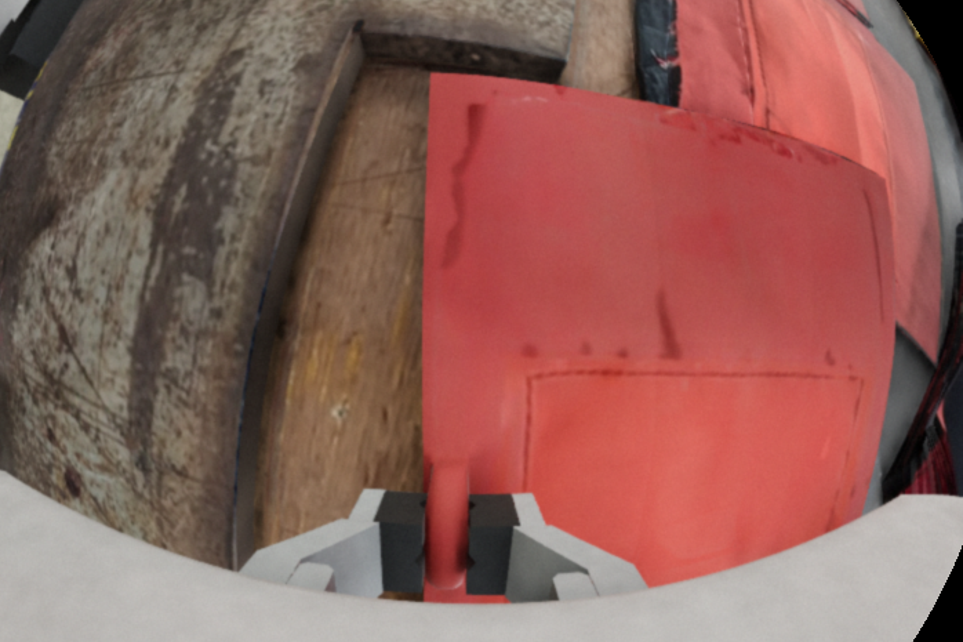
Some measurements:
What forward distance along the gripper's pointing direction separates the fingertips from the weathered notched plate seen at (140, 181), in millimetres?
22 millimetres
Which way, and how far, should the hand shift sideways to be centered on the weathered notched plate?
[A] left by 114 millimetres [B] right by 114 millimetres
[A]
